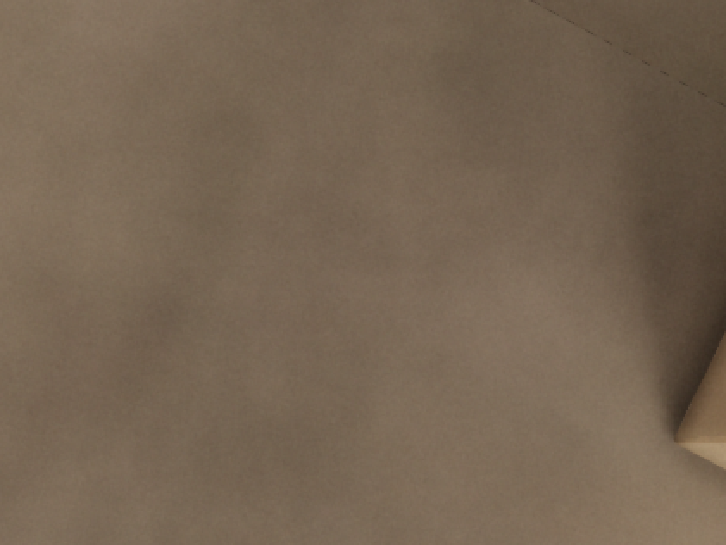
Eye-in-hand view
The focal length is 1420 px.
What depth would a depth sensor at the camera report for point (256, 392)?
39.1 centimetres
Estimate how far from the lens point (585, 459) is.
39.9 centimetres
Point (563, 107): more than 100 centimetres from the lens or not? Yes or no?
No
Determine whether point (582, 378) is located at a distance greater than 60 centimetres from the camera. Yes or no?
No
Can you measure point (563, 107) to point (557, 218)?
3.2 centimetres
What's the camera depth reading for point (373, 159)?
40.3 centimetres
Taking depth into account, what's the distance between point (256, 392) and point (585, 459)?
9.2 centimetres
